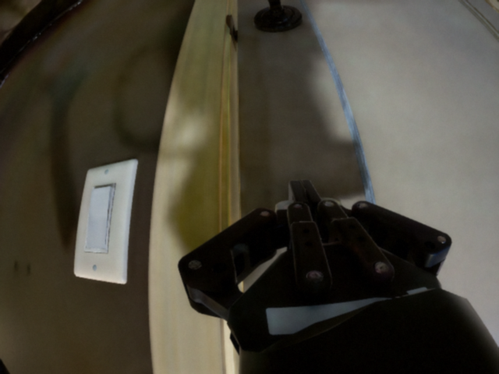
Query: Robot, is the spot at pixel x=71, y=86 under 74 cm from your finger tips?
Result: Yes.
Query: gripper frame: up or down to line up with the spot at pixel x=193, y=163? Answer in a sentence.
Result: Shift up.
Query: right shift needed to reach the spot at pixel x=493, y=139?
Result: Yes.
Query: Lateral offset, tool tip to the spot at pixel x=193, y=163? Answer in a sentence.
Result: That's 8.2 cm left.
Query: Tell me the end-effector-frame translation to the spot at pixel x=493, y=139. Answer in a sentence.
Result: It's 23.6 cm right, 5.6 cm up and 1.6 cm forward in the gripper's frame.
